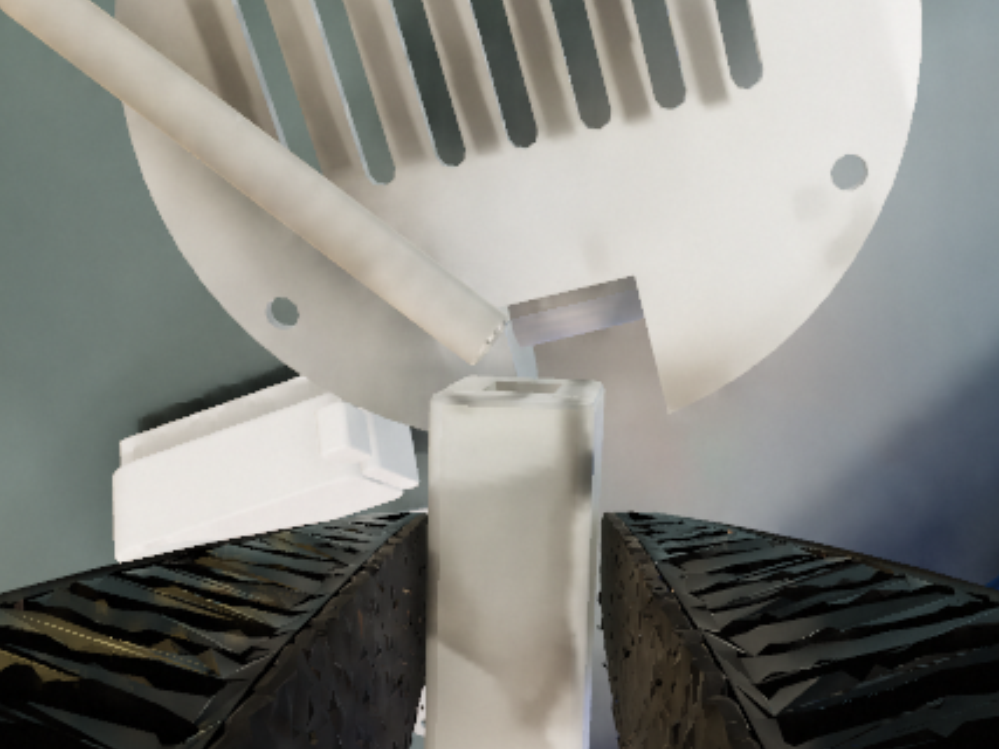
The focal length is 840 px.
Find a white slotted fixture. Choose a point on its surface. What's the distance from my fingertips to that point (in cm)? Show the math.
Where the fingertips would meet: pixel (519, 557), depth ≈ 8.7 cm
White slotted fixture: pixel (649, 204), depth ≈ 8.0 cm
Forward = object depth − fingertip depth = 8.0 − 8.7 = -0.7 cm
Right of the fingertips ≈ 1.3 cm
Down from the fingertips ≈ -3.6 cm
Straight-line distance = √(forward² + right² + down²) = √((-0.7)² + 1.3² + (-3.6)²) = 3.9 cm
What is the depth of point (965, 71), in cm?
17.9
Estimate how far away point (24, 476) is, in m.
0.228
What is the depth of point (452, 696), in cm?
7.3
